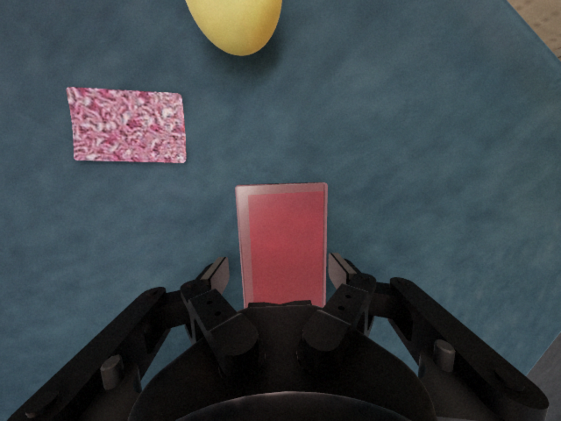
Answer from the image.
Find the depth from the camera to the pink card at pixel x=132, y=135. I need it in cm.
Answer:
Approximately 13.9 centimetres.
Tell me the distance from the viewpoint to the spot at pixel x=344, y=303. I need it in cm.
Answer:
I'd say 7.1 centimetres.
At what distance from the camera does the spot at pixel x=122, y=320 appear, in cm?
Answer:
About 7.2 centimetres.
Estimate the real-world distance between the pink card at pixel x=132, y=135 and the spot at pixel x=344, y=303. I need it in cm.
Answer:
That's roughly 19.3 centimetres.
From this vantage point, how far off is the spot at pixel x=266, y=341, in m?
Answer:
0.061 metres.
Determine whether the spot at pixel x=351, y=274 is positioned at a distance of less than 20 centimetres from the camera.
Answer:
yes
